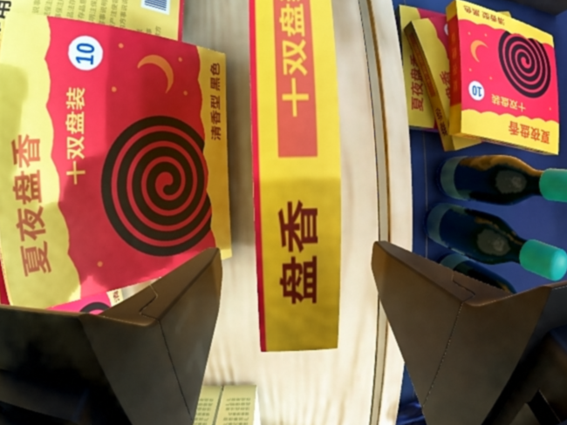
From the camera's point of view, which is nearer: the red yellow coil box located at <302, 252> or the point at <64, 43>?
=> The red yellow coil box located at <302, 252>
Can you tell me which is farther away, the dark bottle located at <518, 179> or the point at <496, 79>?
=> The point at <496, 79>
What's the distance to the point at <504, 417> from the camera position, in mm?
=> Around 48 millimeters
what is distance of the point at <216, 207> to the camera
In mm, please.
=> Around 197 millimeters
